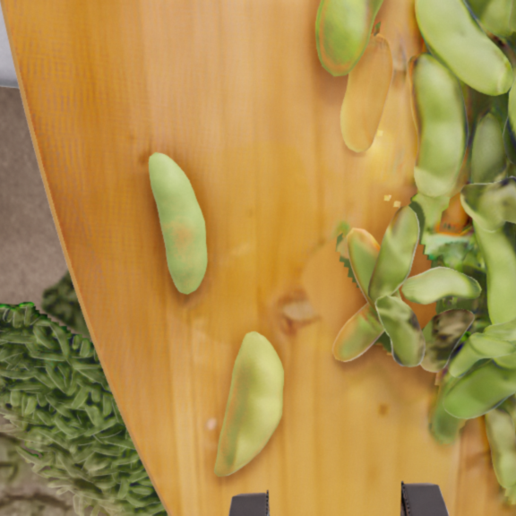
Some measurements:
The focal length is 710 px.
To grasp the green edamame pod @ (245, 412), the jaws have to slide left.
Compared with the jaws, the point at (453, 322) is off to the right.
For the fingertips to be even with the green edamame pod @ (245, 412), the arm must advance 59 mm.
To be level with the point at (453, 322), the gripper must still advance 50 mm.
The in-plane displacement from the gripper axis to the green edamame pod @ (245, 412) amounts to 25 mm to the left and 10 mm down.
